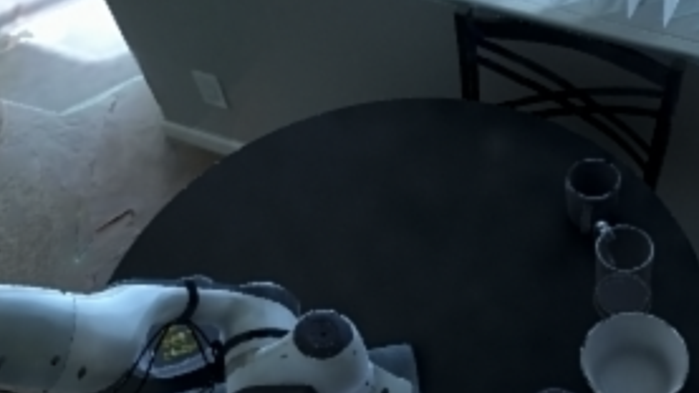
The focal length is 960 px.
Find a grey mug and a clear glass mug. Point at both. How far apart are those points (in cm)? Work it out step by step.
Grey mug: pixel (591, 180), depth ≈ 167.2 cm
Clear glass mug: pixel (627, 248), depth ≈ 153.4 cm
Offset in the image plane ≈ 12.0 cm
Depth offset = 167.2 − 153.4 = 13.8 cm
Straight-line distance = √(offset in the image plane² + depth offset²) = √(12.0² + 13.8²) = 18.3 cm
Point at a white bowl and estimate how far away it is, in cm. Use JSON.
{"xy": [649, 369], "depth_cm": 150.3}
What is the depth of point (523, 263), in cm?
164.7
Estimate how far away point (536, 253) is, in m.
1.66
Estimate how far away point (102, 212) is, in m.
2.74
